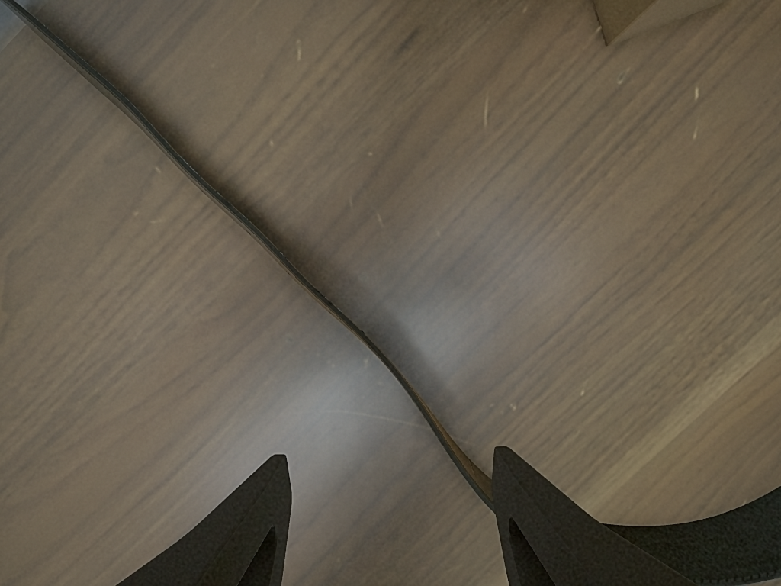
What's the left-right separation from the fingertips to the surface at (370, 526)? Measure in centimeters. Answer in a sentence.
The off-center distance of the surface at (370, 526) from the gripper centerline is 0.9 centimeters left.
Q: lateral offset of the surface at (422, 42) from the end effector's fingertips. Measure in centimeters. Answer in a sentence.
To line the gripper up with the surface at (422, 42), it needs to move 1.7 centimeters right.
Estimate depth: the surface at (294, 156). Measure in centimeters. Answer in a sentence.
Measured from the camera, the surface at (294, 156) is 20.4 centimeters away.
Tell me how much farther the gripper must advance to line up with the surface at (422, 42). Measure in centimeters. Answer in a sentence.
Along the tool axis, the surface at (422, 42) sits beyond the tool tip by 14.8 centimeters.
In camera terms, does the TCP go up or down to point at the surface at (422, 42)? Answer in a sentence.
To aim directly at the surface at (422, 42), the end effector must shift, in its own camera frame, up.
